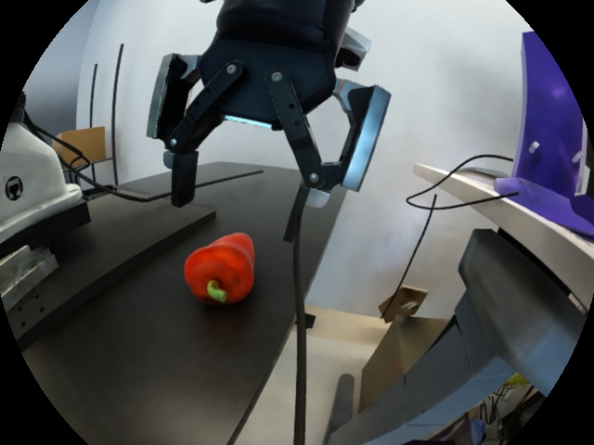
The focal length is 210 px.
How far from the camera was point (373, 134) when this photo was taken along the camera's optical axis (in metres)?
0.10

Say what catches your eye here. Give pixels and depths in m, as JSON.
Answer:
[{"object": "red toy pepper", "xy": [218, 280], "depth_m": 0.136}]

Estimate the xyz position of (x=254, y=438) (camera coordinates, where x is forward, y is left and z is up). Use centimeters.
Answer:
(42.3, 14.0, -71.6)

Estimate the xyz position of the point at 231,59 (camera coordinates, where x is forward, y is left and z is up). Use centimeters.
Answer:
(9.0, 3.7, 9.2)

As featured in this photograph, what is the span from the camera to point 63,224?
11.4 cm

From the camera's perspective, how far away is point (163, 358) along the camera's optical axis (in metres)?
0.09

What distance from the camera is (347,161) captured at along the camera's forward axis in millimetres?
107

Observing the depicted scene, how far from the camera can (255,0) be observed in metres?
0.06

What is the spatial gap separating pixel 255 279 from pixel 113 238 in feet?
0.61

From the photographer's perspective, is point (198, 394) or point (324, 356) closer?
point (198, 394)

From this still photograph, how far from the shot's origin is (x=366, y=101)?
0.310 feet

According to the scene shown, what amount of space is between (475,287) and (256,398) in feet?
0.62

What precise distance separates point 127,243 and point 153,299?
3.73 inches

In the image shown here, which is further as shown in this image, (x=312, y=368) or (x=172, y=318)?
(x=312, y=368)

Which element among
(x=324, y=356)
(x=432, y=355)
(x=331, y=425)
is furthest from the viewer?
(x=324, y=356)

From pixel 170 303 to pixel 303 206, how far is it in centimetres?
12.9

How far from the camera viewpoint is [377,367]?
559 millimetres

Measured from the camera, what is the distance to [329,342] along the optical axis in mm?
859
